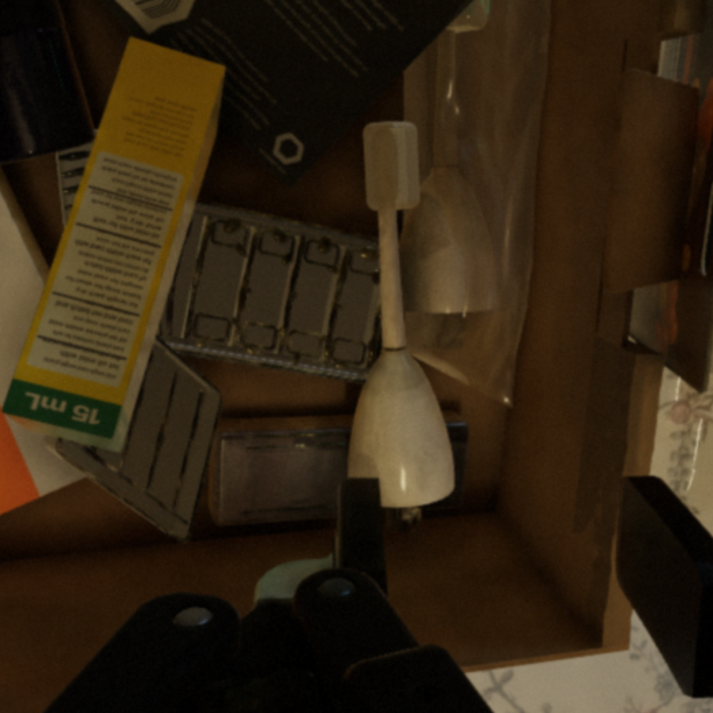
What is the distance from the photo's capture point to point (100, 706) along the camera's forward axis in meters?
0.10

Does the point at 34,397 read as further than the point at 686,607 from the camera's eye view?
Yes

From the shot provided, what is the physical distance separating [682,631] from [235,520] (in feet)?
0.64

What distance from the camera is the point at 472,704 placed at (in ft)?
0.30

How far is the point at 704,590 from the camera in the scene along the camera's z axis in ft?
0.42

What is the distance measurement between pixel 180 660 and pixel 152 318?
0.14 metres

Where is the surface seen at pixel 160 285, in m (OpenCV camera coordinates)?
(-0.050, -0.018, 0.227)

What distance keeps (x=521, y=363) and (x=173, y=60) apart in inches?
6.67

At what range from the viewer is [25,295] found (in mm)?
261

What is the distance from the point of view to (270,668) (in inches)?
4.51

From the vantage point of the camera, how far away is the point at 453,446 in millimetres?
326

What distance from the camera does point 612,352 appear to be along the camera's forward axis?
0.856ft

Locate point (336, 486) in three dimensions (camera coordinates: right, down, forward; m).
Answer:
(-0.007, 0.045, 0.317)

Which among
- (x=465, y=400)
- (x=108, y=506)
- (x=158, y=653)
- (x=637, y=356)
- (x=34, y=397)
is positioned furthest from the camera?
(x=465, y=400)

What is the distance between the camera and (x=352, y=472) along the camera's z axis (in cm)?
29.8

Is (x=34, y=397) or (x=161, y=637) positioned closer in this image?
(x=161, y=637)

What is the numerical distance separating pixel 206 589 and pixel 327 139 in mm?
149

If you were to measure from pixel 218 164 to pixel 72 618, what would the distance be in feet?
0.49

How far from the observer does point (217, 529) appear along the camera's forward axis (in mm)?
329

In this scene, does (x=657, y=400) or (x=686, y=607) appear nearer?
(x=686, y=607)

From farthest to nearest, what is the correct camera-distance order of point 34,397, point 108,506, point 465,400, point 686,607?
1. point 465,400
2. point 108,506
3. point 34,397
4. point 686,607

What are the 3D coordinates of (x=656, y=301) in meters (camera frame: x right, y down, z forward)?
(0.090, -0.016, 0.263)

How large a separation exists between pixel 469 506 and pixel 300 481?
7.8 centimetres
